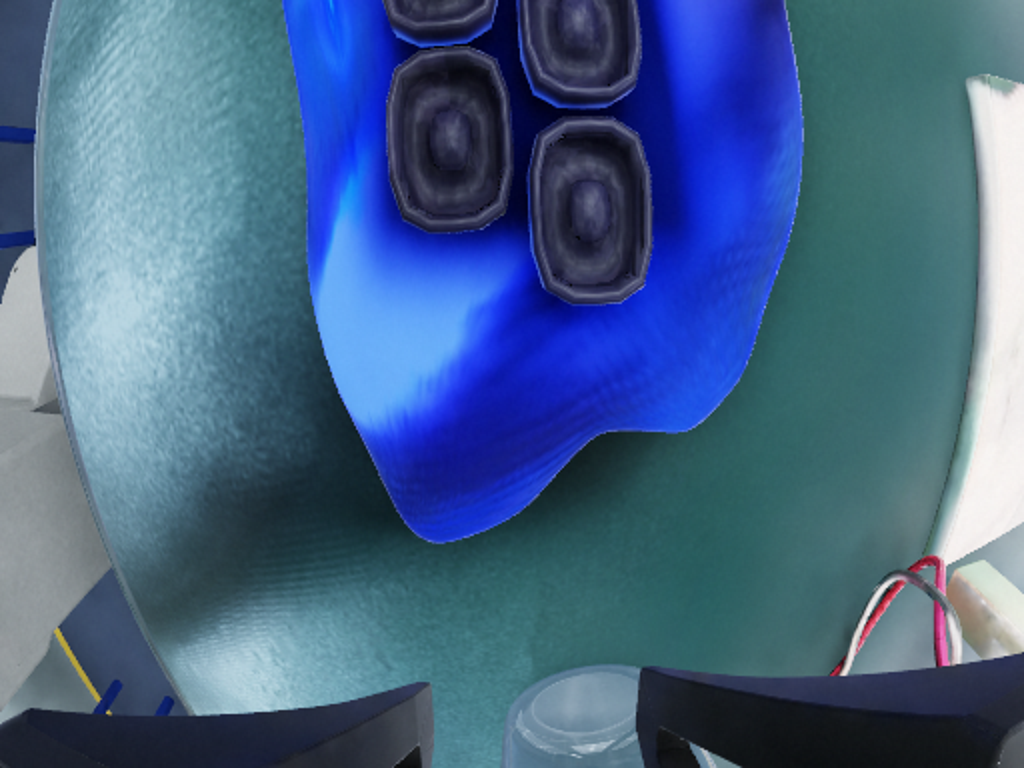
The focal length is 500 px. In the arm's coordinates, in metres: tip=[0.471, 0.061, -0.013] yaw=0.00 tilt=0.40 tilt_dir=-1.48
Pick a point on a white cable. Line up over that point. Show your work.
White cable: at (957, 653)
Where the gripper would land: (516, 511)
Offset right in the picture ≈ 0.152 m
Offset up in the picture ≈ -0.039 m
Picture right, in the arm's axes = (cos(yaw), sin(yaw)) = (cos(0.00), sin(0.00)) = (1.000, 0.000)
Picture up, in the arm's axes = (-sin(yaw), cos(yaw)) = (0.000, 1.000)
Move = offset right × picture right + offset up × picture up = 0.152 × (1.000, 0.000) + (-0.039) × (0.000, 1.000) = (0.152, -0.039) m
Goal = tip + move = (0.471, 0.061) + (0.152, -0.039) = (0.623, 0.022) m
Length of the move = √(0.152² + (-0.039)²) = 0.157 m
Already lined up (within 0.02 m)? 0.157 ≥ 0.02, so no
